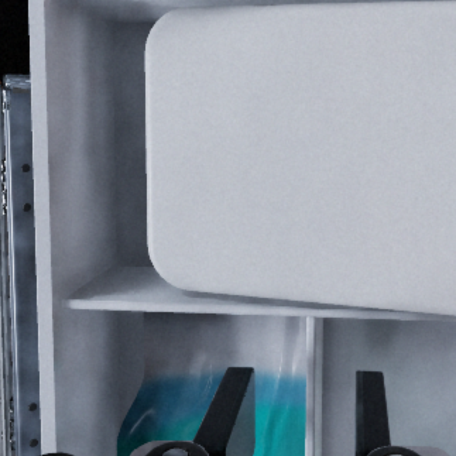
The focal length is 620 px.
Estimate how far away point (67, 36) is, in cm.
16.0
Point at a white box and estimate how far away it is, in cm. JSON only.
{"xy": [442, 147], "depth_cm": 14.2}
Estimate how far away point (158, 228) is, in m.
0.161
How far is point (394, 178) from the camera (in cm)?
14.5
